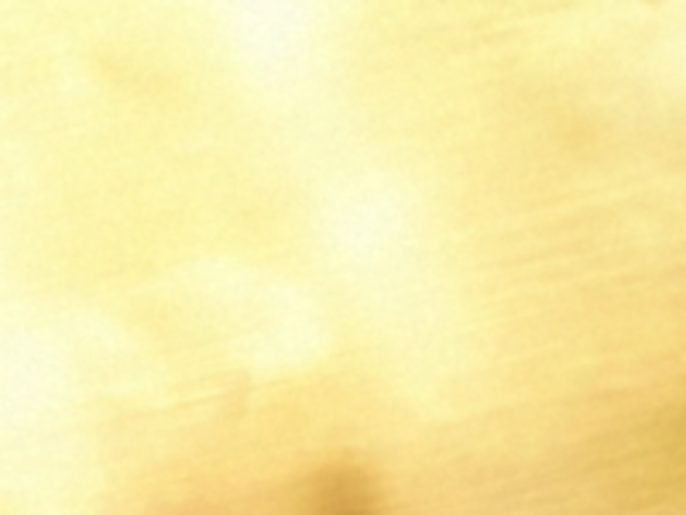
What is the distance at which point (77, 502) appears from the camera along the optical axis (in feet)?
0.46

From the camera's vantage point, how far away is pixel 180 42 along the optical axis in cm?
14.7

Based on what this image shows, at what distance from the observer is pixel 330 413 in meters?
0.15

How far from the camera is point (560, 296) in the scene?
0.560ft

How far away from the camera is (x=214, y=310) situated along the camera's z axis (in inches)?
5.84

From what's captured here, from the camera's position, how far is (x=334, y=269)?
0.512ft

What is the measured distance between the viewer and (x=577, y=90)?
0.17 meters

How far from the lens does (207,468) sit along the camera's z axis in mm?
147

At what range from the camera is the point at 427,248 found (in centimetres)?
16.2
